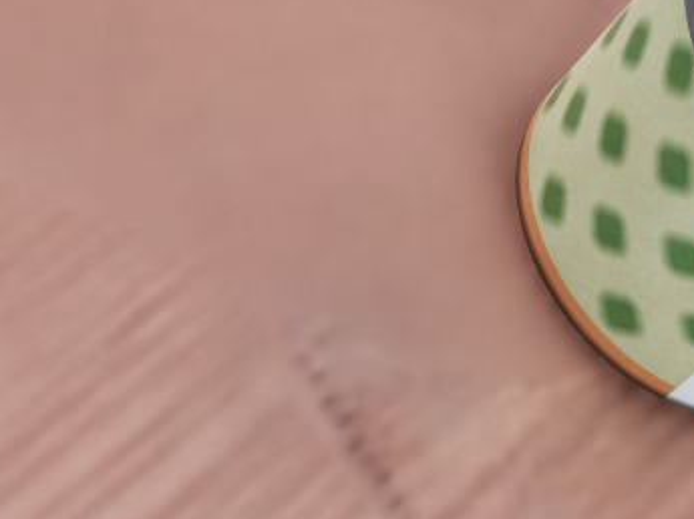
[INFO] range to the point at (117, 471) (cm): 26
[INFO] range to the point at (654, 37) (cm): 28
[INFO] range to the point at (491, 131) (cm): 32
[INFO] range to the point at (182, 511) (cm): 26
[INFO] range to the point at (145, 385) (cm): 27
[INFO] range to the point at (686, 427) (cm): 30
